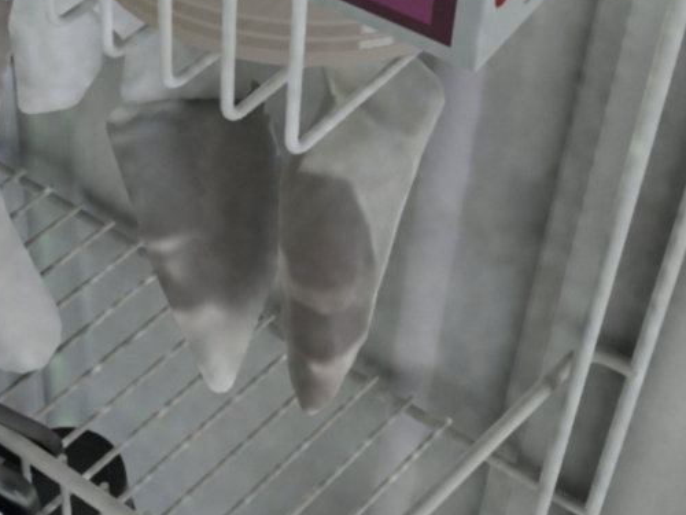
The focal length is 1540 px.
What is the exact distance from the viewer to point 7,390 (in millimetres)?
458

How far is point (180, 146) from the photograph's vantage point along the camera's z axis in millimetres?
395

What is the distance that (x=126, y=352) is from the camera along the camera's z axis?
567 mm

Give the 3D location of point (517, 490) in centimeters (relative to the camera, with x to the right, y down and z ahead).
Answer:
(5.3, 7.1, 47.0)

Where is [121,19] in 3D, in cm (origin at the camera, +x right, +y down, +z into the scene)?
(-5.5, -5.9, 38.1)

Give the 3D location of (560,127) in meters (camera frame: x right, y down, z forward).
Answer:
(0.055, -0.033, 0.387)

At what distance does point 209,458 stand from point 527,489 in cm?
15.2

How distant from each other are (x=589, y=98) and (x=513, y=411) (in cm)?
8.1

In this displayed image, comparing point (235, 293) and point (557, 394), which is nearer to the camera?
point (235, 293)

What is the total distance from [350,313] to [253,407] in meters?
0.187

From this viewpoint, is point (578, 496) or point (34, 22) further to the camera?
point (578, 496)

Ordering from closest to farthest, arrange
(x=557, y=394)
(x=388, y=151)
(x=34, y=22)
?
(x=388, y=151) < (x=34, y=22) < (x=557, y=394)

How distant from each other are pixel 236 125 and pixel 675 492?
0.158m

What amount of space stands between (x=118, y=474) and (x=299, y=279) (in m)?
0.188

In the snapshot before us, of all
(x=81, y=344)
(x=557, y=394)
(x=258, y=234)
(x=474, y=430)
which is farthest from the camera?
(x=81, y=344)

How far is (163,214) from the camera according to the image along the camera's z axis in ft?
1.296

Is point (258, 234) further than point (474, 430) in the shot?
No

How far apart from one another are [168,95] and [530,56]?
0.304 ft

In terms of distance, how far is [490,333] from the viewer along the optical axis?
0.449m

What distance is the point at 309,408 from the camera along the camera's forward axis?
1.215ft

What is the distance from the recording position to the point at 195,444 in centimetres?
57.7

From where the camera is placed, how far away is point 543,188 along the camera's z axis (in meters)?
0.403

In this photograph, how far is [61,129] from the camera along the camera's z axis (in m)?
0.518
